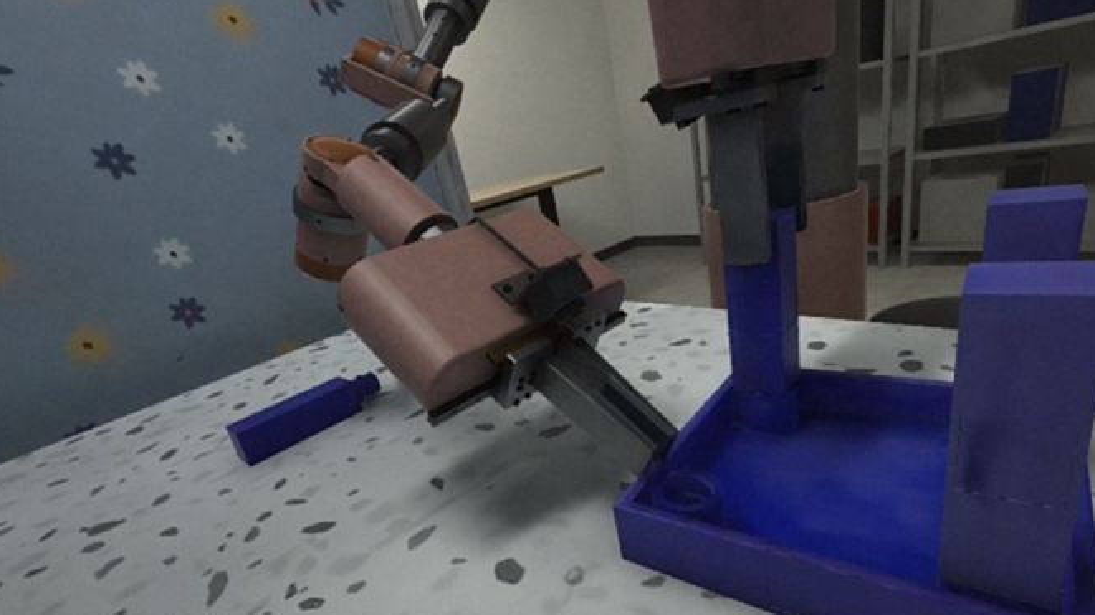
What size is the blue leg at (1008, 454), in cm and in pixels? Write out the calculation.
True size ≈ 10.3 cm
Edges: (982, 591), (1046, 261)
Size in pixels = √((1046 - 982)² + (591 - 261)²) = 336 px
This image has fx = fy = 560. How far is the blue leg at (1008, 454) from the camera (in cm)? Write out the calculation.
Depth = focal length × true size / size in pixels = 560 × 10.3 / 336 = 17.2 cm
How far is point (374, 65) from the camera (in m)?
0.628
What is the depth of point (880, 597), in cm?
19.0
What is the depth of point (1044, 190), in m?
0.229
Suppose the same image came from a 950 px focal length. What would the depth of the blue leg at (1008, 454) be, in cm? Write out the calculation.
Depth = focal length × true size / size in pixels = 950 × 10.3 / 336 = 29.1 cm
